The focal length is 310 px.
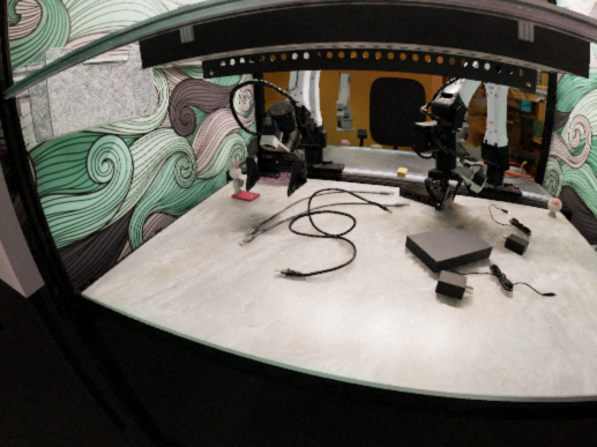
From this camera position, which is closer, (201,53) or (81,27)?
(201,53)

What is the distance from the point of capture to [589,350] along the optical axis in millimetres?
309

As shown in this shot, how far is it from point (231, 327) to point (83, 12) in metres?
0.681

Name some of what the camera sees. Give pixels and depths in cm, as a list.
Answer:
- dark grey box [446,240]: 57.3 cm
- black power adapter [457,289]: 45.0 cm

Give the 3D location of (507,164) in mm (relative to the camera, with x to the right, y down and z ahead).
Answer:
(646, -183, 803)

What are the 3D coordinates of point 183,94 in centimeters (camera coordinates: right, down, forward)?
(-33.0, -38.0, 81.2)

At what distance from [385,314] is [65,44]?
0.756 m

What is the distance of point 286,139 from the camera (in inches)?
29.26

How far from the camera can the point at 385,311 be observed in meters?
0.444

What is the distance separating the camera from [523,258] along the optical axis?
0.552 meters

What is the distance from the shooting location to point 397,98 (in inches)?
89.16

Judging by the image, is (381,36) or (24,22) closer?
(381,36)

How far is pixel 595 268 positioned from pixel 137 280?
3.256ft

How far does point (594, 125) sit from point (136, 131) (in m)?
1.312

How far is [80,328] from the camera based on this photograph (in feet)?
1.637

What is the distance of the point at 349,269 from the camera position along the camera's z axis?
1.786 feet

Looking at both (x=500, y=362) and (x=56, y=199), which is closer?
(x=500, y=362)

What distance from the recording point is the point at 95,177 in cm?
56.3
